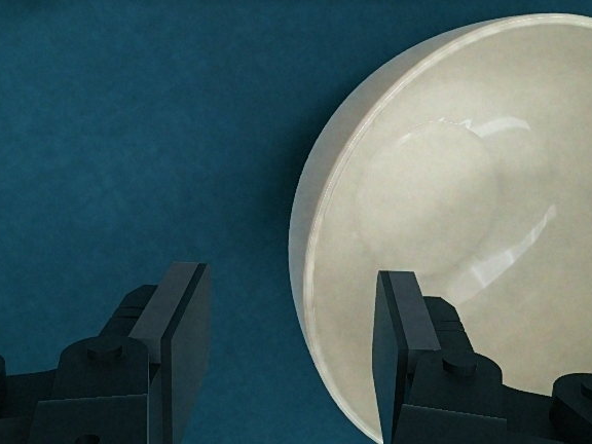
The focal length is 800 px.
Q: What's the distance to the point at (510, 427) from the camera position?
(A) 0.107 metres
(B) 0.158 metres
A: (A) 0.107 metres
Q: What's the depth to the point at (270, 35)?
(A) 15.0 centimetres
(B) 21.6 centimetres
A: (B) 21.6 centimetres
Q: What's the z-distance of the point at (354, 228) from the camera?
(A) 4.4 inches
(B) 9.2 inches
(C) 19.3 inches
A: (B) 9.2 inches
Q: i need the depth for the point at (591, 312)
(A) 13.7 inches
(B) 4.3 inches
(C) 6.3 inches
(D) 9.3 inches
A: (D) 9.3 inches
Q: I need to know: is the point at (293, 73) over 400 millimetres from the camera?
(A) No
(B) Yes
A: (A) No
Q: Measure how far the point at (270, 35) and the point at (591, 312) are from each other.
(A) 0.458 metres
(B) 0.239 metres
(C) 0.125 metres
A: (C) 0.125 metres
